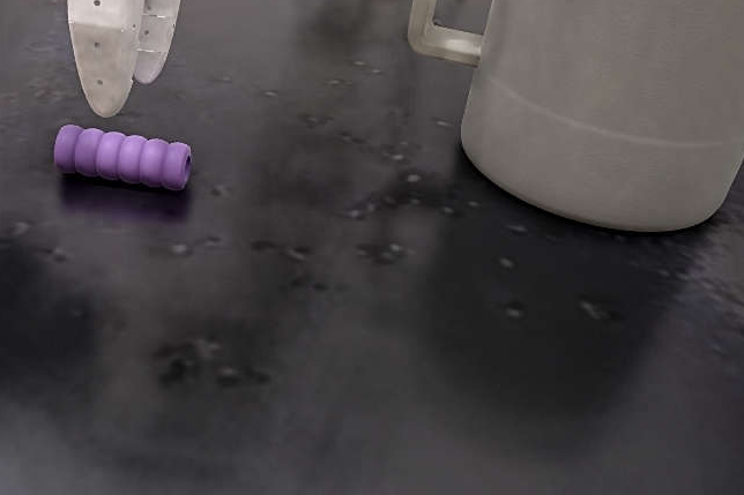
How long is the purple pen grip, in cm? Return JSON.
Answer:
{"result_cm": 4}
What's the depth to the purple pen grip, in cm? Return JSON.
Answer:
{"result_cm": 22}
